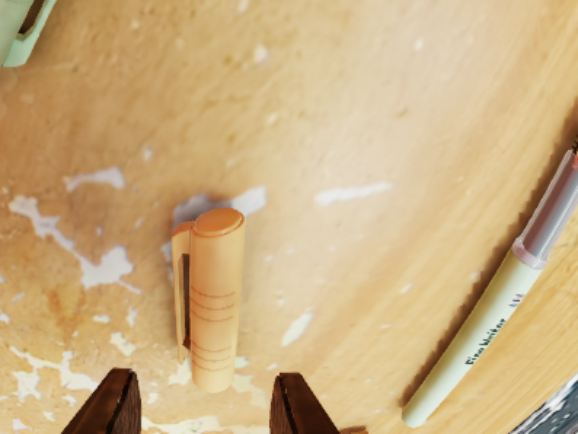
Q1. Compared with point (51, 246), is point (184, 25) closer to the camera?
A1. yes

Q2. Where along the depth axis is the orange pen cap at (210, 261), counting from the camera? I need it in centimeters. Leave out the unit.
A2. 10.4

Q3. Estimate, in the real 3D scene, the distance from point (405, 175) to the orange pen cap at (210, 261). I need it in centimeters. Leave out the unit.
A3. 5.1

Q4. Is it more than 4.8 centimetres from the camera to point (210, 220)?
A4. yes

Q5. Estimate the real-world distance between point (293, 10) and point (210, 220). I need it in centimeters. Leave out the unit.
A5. 4.9

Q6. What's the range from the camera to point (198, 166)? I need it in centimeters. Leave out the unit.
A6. 10.5

